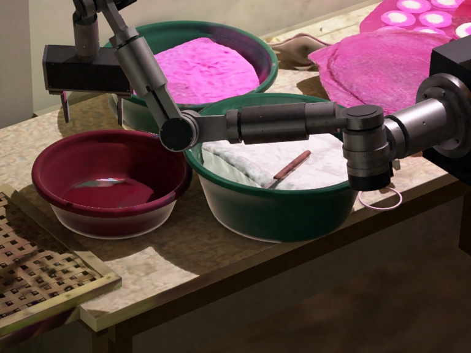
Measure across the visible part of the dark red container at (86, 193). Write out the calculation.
Actual size ≈ 30.1 cm
Edge pixels: (32, 184), (190, 184)
Apparent size = 190 - 32 = 158 px
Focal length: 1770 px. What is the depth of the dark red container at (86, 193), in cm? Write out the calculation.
Depth = focal length × actual size / apparent size = 1770 × 30.1 / 158 = 337.2 cm
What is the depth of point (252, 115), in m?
3.06
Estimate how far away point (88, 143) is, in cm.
353.7
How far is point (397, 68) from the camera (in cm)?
381.6
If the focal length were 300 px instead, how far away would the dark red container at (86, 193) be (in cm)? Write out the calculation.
Depth = focal length × actual size / apparent size = 300 × 30.1 / 158 = 57.2 cm
